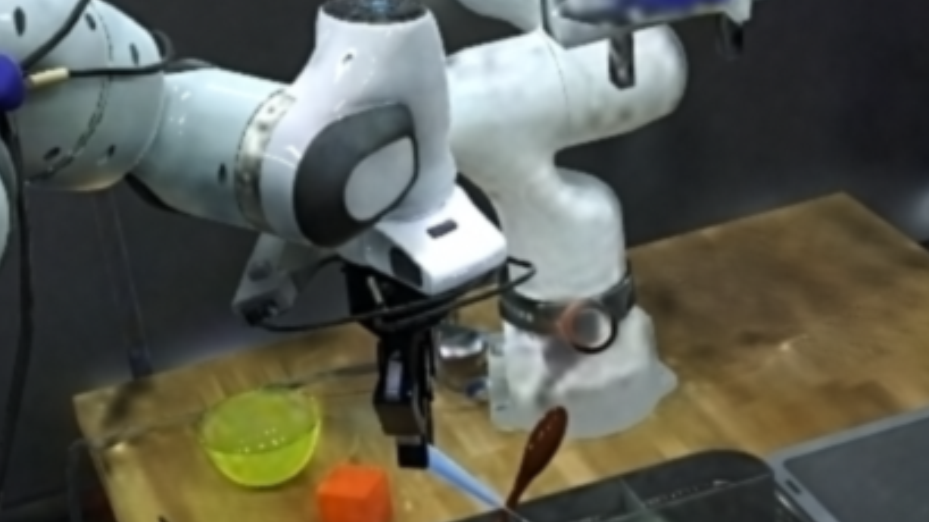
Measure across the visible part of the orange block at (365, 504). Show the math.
Physical size ≈ 7.2 cm
Endpoints: (318, 499), (392, 508)
Size in pixels = √((392 - 318)² + (508 - 499)²) = 75 px
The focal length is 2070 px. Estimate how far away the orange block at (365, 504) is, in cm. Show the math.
Distance from the camera = focal length × physical size / size in pixels = 2070 × 7.2 / 75 = 198.7 cm
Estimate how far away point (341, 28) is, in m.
1.297
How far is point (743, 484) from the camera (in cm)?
160.8
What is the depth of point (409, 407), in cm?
140.6
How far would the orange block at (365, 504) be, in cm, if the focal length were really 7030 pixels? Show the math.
Distance from the camera = focal length × physical size / size in pixels = 7030 × 7.2 / 75 = 674.9 cm
